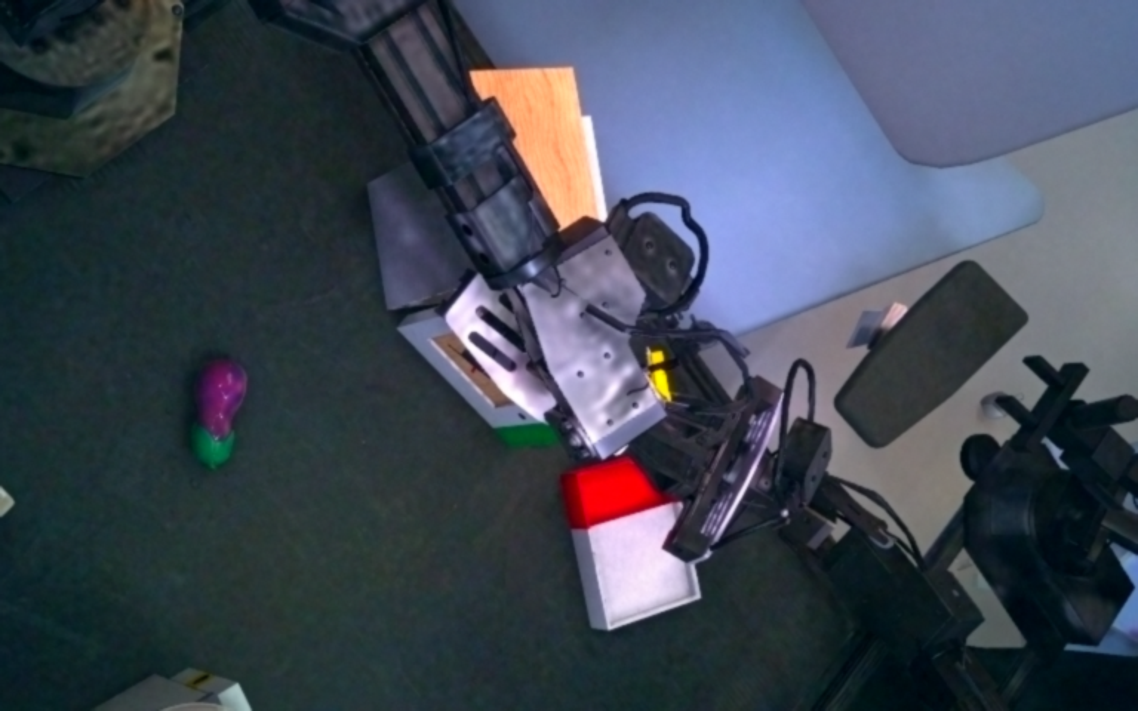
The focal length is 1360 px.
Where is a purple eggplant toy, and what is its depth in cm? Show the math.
Pixel: (211, 446)
Endpoints: (207, 467), (225, 360)
Apparent size = sqrt((225 - 207)**2 + (467 - 360)**2) = 109 px
Physical size ~ 8.2 cm
Distance from the camera = focal length * physical size / apparent size = 1360 * 8.2 / 109 = 102.3 cm
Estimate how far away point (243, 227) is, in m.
1.066
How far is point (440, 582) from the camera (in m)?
1.125
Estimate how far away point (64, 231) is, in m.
0.995
